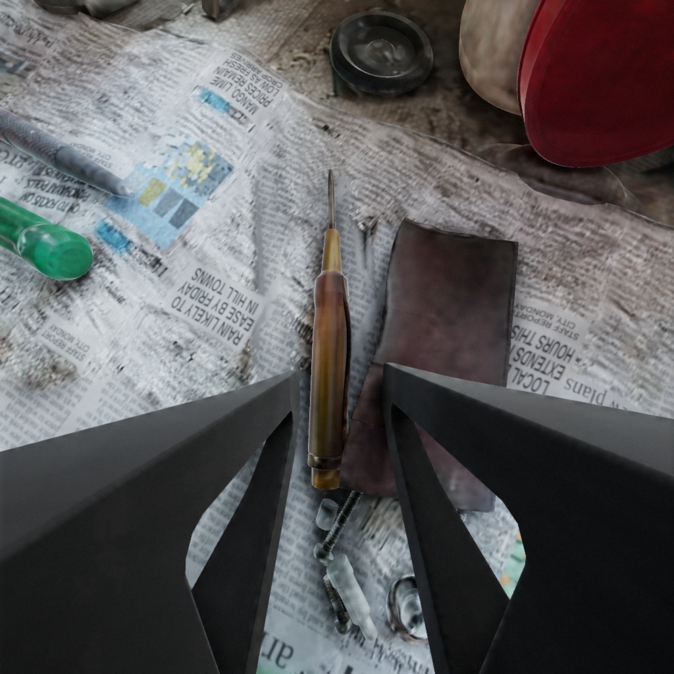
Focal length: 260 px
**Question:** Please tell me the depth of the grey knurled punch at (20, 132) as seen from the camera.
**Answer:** 10.9 cm

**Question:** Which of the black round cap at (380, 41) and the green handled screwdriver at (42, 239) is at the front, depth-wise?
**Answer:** the green handled screwdriver

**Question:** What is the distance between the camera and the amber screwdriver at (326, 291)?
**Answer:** 9.2 cm

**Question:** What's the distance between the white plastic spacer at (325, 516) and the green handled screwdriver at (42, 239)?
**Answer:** 13.9 cm

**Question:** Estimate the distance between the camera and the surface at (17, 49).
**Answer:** 13.7 cm

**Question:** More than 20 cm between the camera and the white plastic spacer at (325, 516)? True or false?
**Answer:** false

